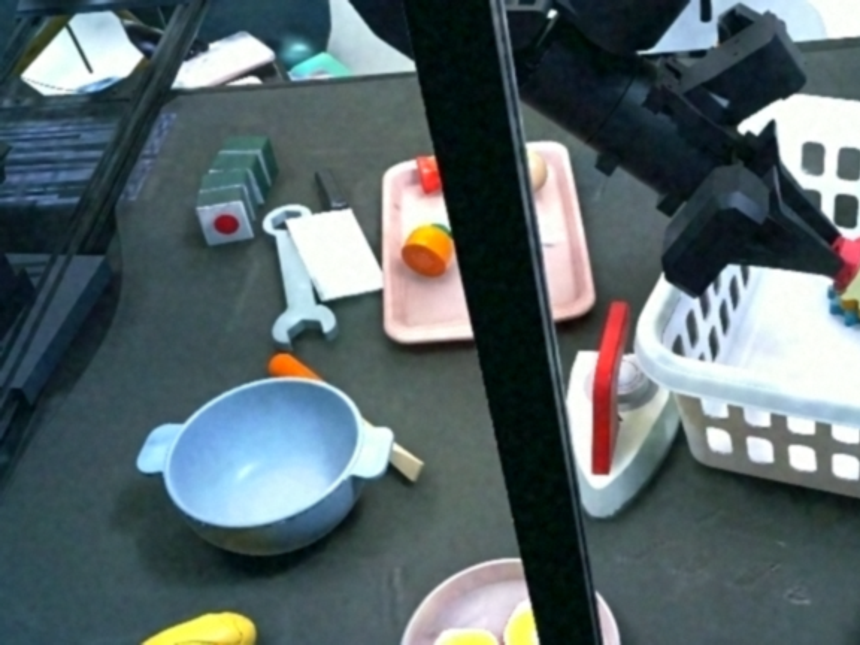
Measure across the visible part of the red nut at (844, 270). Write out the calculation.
True span: about 2.9 cm
Edge pixels: (841, 290), (850, 240)
Span in the image = sqrt((850 - 841)^2 + (290 - 240)^2) = 51 px
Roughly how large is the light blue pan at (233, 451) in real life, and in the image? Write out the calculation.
True span: about 12.1 cm
Edge pixels: (192, 529), (334, 388)
Span in the image = sqrt((334 - 192)^2 + (529 - 388)^2) = 200 px
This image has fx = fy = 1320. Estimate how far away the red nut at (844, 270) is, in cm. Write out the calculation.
Depth = focal length * true span / span in the image = 1320 * 2.9 / 51 = 75.1 cm
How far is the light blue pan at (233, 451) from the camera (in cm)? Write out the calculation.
Depth = focal length * true span / span in the image = 1320 * 12.1 / 200 = 79.9 cm
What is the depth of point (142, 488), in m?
0.851
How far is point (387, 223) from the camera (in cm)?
100.4
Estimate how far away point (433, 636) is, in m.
0.726
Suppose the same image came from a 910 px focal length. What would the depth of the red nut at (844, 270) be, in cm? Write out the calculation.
Depth = focal length * true span / span in the image = 910 * 2.9 / 51 = 51.7 cm
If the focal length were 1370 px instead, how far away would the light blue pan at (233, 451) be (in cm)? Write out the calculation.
Depth = focal length * true span / span in the image = 1370 * 12.1 / 200 = 82.9 cm
